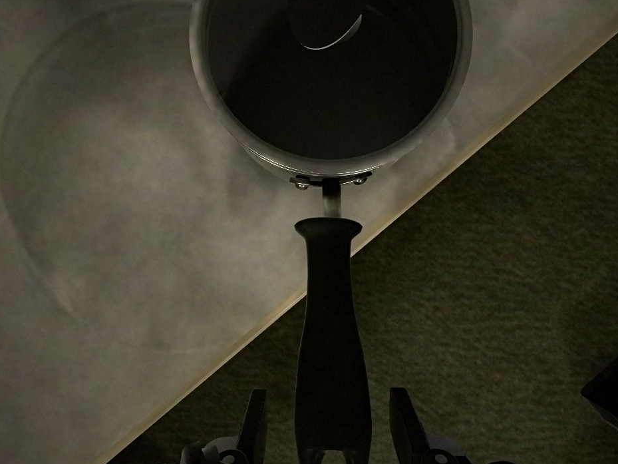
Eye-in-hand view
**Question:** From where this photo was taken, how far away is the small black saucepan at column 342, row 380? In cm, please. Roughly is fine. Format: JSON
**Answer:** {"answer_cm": 16}

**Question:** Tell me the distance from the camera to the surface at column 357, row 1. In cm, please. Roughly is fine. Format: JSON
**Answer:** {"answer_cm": 15}

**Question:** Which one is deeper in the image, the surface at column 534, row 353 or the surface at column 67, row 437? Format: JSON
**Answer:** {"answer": "surface at column 534, row 353"}

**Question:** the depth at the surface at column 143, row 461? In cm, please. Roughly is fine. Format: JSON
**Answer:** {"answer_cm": 71}

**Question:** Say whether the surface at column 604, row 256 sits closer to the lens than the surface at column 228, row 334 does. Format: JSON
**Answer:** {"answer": false}

